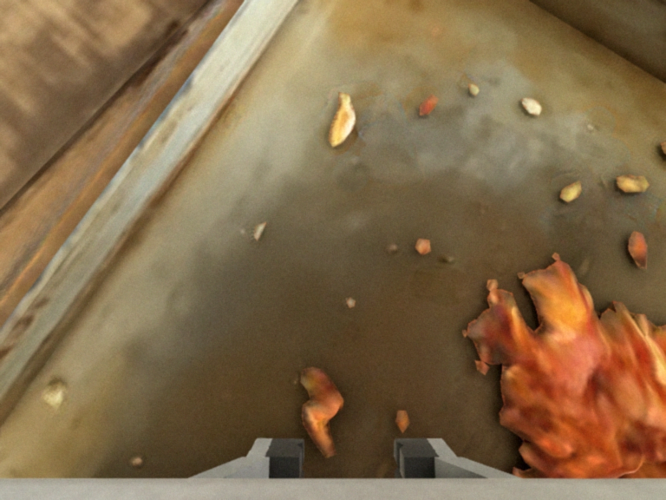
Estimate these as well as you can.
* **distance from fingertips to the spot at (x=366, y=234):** 8.1 centimeters
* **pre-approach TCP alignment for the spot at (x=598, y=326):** right 9.6 centimeters / up 4.1 centimeters
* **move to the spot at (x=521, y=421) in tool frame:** right 6.4 centimeters / up 0.7 centimeters / forward 1.7 centimeters
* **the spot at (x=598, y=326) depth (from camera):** 13.9 centimeters
